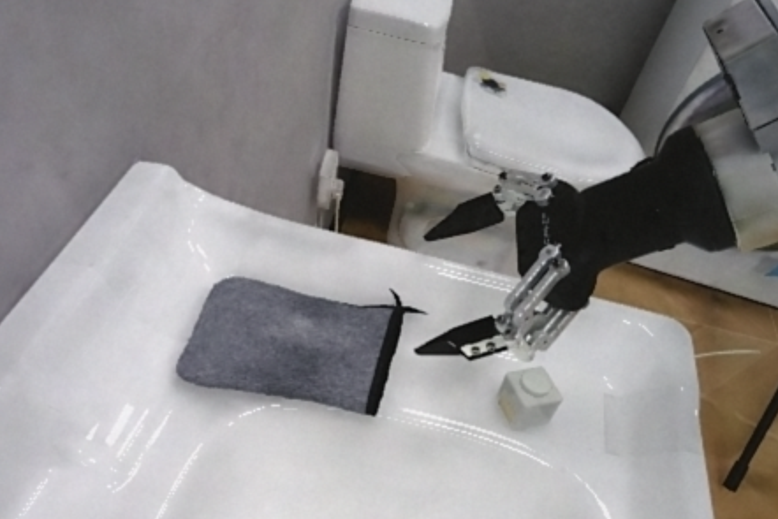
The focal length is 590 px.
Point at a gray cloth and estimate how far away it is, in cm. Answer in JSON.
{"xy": [234, 314], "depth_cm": 44.7}
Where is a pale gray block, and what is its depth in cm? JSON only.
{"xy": [528, 387], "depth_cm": 42.1}
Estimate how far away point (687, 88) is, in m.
1.310
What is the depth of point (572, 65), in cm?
194.2
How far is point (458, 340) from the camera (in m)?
0.349
